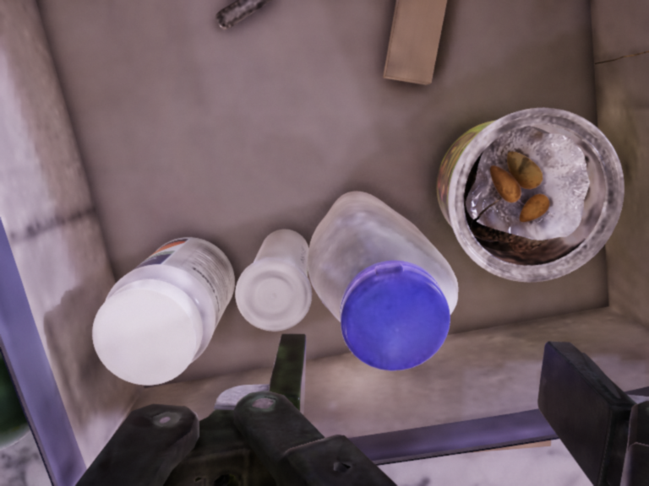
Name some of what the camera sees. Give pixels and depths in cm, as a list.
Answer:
- metal utensil [250, 7]: 30.3 cm
- block [409, 58]: 30.0 cm

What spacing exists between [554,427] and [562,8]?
0.250m

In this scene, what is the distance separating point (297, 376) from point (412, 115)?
22.4 centimetres

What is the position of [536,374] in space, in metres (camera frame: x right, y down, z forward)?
(0.109, 0.068, 0.289)

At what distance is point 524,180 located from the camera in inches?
10.91

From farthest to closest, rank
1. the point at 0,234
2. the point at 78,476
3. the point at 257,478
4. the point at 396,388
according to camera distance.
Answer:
the point at 396,388
the point at 78,476
the point at 0,234
the point at 257,478

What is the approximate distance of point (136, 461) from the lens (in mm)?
94

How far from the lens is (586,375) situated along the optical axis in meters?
0.137

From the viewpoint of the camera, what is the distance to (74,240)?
0.301 metres

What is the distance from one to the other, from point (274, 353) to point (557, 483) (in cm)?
21.2

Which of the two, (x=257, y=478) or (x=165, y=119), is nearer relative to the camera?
(x=257, y=478)

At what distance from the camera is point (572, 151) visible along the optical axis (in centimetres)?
28.0

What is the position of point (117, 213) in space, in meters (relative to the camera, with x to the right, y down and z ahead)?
(-0.123, -0.017, 0.333)

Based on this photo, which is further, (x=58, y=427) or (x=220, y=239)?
(x=220, y=239)

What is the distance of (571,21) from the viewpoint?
0.311m

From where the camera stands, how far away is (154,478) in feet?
0.301

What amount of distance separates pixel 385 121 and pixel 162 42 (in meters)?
0.133

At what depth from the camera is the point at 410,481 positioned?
37.8 centimetres
